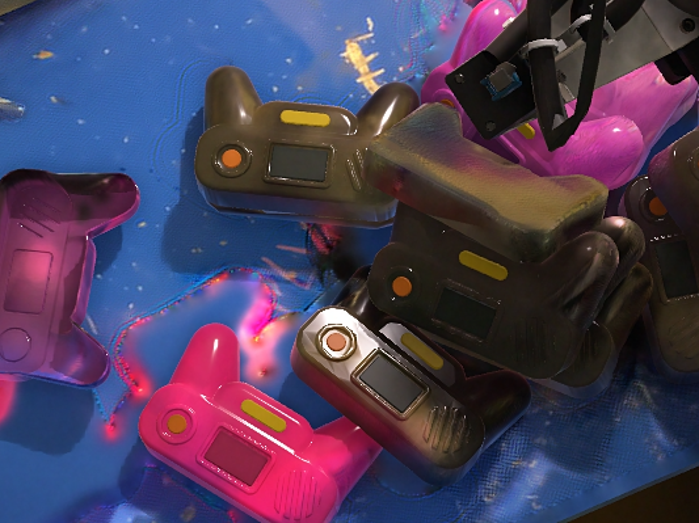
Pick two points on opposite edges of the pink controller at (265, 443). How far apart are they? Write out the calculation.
Physical size: about 10.8 cm
Edge pixels: (171, 378), (344, 498)
Size in pixels = sqrt((344 - 171)^2 + (498 - 378)^2) = 211 px
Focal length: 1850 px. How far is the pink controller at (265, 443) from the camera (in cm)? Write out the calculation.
Depth = focal length * physical size / size in pixels = 1850 * 10.8 / 211 = 94.7 cm
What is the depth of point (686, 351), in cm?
94.1
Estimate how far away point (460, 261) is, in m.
0.906
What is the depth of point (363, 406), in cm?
92.0
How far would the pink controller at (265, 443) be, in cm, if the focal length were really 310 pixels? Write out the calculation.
Depth = focal length * physical size / size in pixels = 310 * 10.8 / 211 = 15.9 cm
